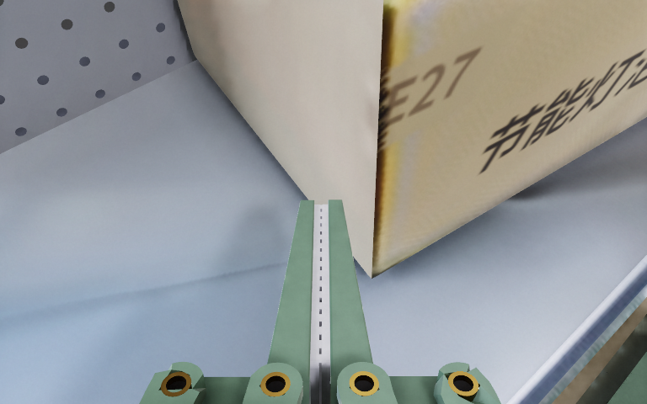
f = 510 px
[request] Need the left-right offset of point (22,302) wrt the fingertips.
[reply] Around 13.7 cm to the left.
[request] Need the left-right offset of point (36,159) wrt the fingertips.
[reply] Around 15.8 cm to the left.
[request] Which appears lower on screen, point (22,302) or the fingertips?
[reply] Point (22,302) is lower in the photo.
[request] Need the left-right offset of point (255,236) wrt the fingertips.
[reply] Around 3.3 cm to the left.
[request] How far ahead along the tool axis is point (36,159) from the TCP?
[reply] Looks like 10.9 cm.
